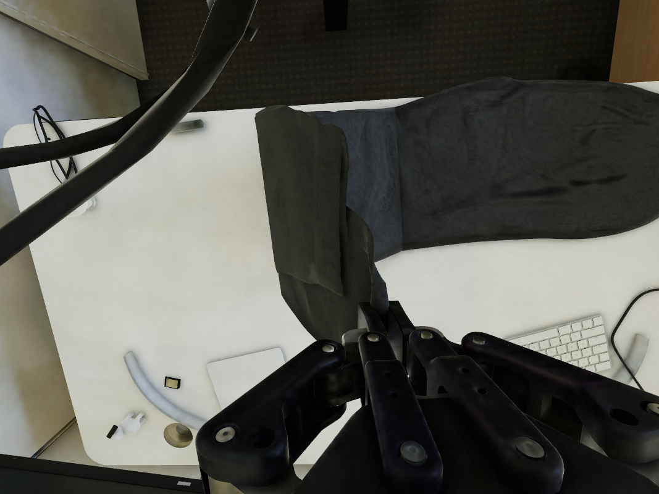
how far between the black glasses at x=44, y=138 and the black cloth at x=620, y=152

95.9 cm

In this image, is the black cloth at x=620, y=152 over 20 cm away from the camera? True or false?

True

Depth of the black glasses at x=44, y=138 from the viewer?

51.7 cm

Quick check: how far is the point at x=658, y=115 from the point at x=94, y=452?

125.8 cm

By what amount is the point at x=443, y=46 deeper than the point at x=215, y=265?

58.3 cm

